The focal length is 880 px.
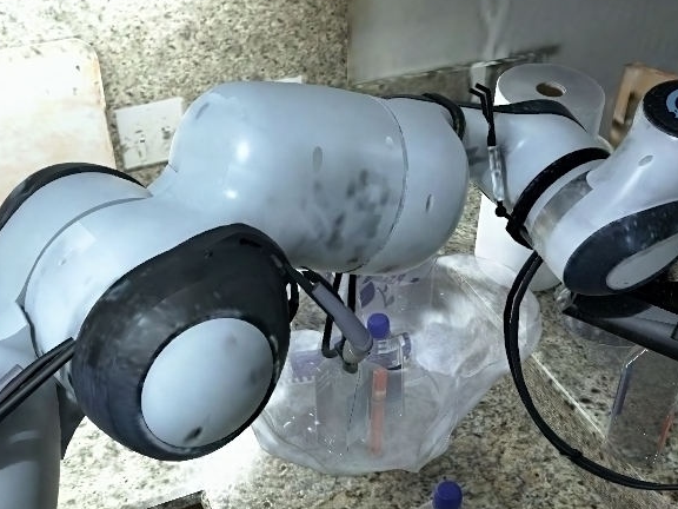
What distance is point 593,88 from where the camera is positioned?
1.214 metres

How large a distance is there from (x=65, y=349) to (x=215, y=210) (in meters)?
0.102

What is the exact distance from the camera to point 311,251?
0.488 m

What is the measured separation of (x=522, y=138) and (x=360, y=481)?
0.622m

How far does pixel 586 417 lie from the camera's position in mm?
1113

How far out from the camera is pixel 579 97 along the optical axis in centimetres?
119.3

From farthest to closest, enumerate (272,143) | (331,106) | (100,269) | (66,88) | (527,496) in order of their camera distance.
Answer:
(66,88), (527,496), (331,106), (272,143), (100,269)

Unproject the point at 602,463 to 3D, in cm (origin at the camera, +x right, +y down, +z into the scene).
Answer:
(34.1, 27.0, 112.4)

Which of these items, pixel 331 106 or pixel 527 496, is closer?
pixel 331 106

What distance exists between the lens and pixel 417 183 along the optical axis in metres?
0.504

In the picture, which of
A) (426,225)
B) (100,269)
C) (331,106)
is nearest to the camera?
(100,269)

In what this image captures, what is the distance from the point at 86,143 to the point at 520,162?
924mm

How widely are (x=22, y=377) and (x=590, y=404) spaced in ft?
2.866

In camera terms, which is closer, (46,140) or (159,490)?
(159,490)

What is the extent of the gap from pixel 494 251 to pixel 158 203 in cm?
90.7

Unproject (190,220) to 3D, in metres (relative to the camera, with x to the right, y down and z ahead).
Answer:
(-0.074, -0.017, 0.439)

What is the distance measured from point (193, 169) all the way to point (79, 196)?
0.063 meters

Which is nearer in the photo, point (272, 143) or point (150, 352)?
point (150, 352)

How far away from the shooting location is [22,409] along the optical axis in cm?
42.4

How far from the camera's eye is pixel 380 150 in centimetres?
48.9

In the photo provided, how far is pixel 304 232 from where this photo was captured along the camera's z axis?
474mm

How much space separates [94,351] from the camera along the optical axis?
1.279 feet

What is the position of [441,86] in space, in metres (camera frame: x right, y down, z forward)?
(0.202, -0.329, 1.731)
